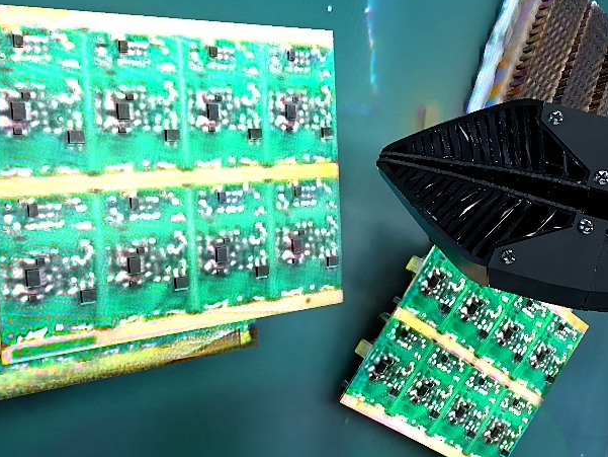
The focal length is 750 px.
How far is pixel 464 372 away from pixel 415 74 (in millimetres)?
149

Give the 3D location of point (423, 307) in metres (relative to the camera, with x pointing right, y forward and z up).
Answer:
(0.055, 0.348, -0.037)

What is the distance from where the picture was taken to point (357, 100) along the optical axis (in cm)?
35.0

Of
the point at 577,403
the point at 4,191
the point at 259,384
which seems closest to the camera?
the point at 4,191

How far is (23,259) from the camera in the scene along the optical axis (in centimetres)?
20.7

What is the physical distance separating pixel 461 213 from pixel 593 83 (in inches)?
8.63

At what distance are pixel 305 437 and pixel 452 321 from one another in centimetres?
8.9

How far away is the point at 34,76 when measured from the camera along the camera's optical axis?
0.21 metres

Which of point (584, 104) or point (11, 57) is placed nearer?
point (11, 57)

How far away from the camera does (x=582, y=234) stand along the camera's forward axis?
0.746 ft

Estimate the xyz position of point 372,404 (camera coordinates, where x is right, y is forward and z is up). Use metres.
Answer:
(0.032, 0.348, -0.082)

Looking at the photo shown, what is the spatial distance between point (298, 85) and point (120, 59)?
0.07 metres

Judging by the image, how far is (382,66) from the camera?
1.175 feet

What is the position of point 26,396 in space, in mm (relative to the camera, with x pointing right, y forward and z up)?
(-100, 265, -60)

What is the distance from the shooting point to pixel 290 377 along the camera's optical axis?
0.33m

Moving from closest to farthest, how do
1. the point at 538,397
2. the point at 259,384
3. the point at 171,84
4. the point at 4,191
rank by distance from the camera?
the point at 4,191 < the point at 171,84 < the point at 259,384 < the point at 538,397

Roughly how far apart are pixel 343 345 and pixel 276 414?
4.7cm

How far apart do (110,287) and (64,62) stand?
66mm

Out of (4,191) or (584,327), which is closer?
(4,191)

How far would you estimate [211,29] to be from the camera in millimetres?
239

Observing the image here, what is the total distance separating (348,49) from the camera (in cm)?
34.5

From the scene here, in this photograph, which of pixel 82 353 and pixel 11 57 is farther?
pixel 82 353

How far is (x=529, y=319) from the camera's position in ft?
1.26
